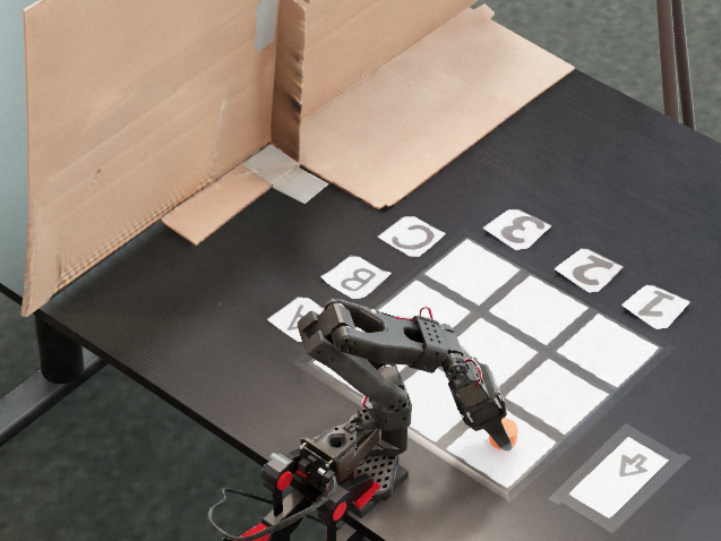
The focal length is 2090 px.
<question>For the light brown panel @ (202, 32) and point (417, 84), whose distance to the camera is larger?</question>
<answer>point (417, 84)</answer>
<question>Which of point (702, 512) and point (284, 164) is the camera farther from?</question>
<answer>point (284, 164)</answer>
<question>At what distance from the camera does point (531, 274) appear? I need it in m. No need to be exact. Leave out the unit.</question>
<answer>2.5</answer>
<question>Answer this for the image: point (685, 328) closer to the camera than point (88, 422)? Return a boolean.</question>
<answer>True</answer>
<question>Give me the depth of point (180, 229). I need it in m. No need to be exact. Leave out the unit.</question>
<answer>2.6</answer>
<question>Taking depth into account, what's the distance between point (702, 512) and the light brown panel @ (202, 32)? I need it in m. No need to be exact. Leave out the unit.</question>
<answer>0.8</answer>
